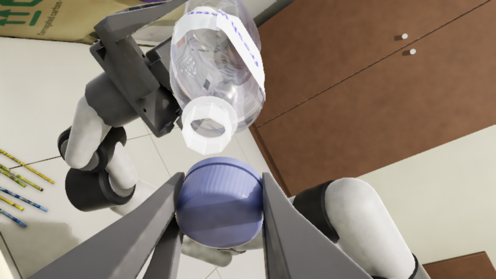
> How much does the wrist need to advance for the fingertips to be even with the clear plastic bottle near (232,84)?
0.079 m
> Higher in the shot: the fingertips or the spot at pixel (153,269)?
the fingertips
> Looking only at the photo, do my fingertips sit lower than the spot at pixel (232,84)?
yes
